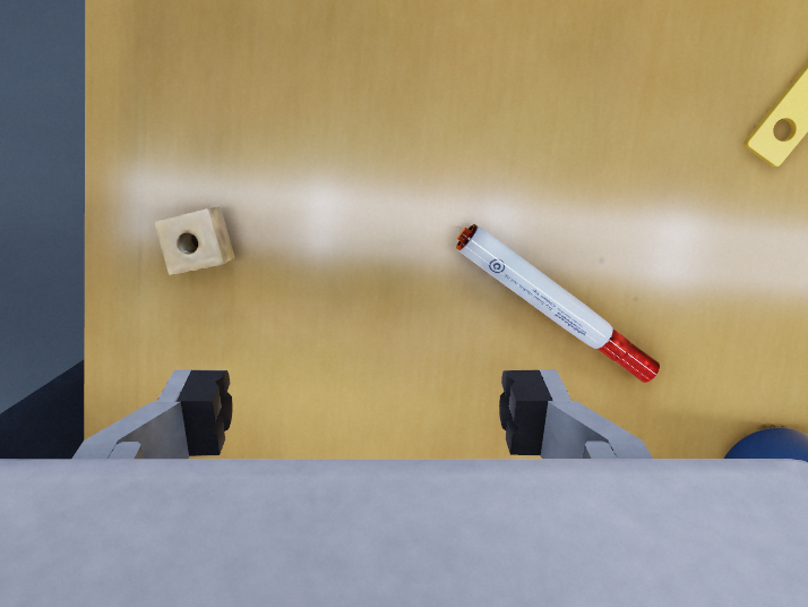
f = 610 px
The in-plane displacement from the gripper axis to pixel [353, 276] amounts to 0.4 in left and 1.7 in down.
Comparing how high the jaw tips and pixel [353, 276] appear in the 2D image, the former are lower.
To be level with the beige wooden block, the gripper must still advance 6.0 in.
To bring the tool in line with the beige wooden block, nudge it left.
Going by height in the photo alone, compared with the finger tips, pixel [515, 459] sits lower.
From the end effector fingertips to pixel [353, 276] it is 6.9 in.
